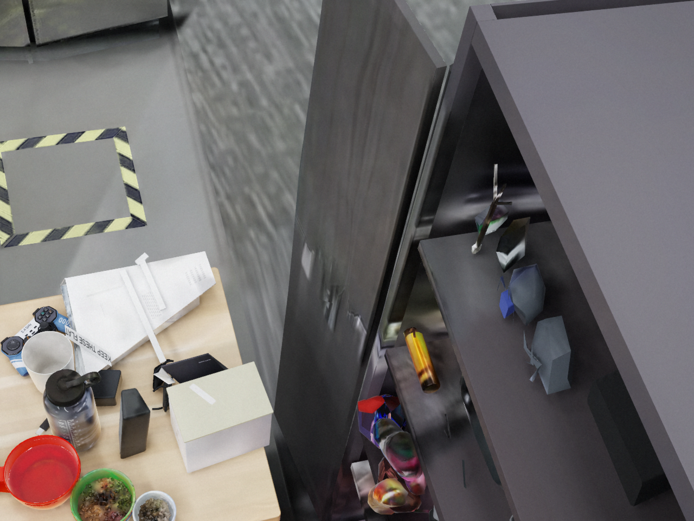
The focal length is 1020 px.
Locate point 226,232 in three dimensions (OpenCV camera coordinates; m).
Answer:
(-0.430, -0.100, 3.634)

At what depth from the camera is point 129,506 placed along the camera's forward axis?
1.93m

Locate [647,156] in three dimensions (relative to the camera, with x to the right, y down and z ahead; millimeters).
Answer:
(377, -130, 1280)

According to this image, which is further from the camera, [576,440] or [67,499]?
[67,499]

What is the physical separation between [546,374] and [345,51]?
670 millimetres

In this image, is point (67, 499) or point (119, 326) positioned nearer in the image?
point (67, 499)

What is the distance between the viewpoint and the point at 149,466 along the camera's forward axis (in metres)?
2.02

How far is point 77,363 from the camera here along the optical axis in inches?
83.07

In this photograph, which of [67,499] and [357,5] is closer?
[357,5]

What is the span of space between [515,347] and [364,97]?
507mm

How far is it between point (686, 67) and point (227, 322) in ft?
3.85

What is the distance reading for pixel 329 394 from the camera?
2.53m

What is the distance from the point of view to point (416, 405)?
2.02 meters

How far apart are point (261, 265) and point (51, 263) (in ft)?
2.34

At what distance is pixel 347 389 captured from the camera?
7.794 feet

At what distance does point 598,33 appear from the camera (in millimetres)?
1399

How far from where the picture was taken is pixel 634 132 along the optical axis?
130.1cm
